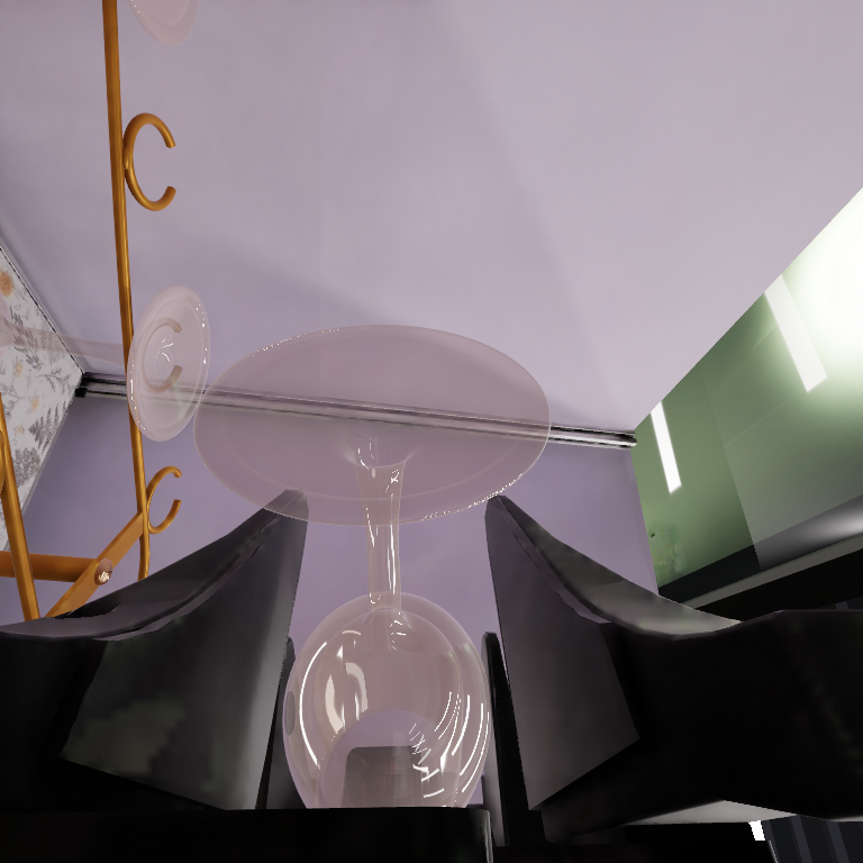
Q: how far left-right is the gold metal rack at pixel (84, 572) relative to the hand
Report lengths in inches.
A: 4.9 in to the left
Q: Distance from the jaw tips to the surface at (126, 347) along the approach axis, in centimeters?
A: Approximately 8.5 cm
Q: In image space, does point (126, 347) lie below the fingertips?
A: No
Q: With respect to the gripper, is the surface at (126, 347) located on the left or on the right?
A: Left
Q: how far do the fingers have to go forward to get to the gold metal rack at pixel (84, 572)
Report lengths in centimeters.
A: Approximately 1.0 cm
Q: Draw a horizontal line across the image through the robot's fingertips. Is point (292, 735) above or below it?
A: Below
